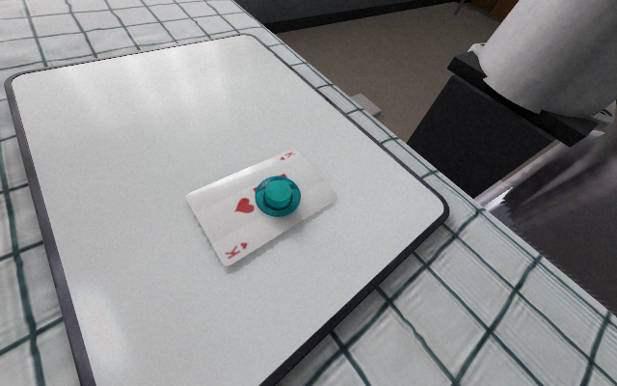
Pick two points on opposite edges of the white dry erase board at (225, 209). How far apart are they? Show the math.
Real size ≈ 23.6 cm
Edges: (46, 254), (405, 164)
Size in pixels = √((405 − 46)² + (254 − 164)²) = 370 px
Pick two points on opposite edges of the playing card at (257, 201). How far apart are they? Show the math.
Real size ≈ 8.5 cm
Edges: (204, 232), (315, 169)
Size in pixels = √((315 − 204)² + (232 − 169)²) = 128 px
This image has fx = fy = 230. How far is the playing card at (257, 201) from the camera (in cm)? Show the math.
Depth = focal length × real size / size in pixels = 230 × 8.5 / 128 = 15.3 cm
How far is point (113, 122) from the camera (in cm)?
17.5
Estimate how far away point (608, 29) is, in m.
0.209
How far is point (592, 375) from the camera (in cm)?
13.0
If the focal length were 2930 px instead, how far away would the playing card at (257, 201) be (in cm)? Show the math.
Depth = focal length × real size / size in pixels = 2930 × 8.5 / 128 = 194.6 cm
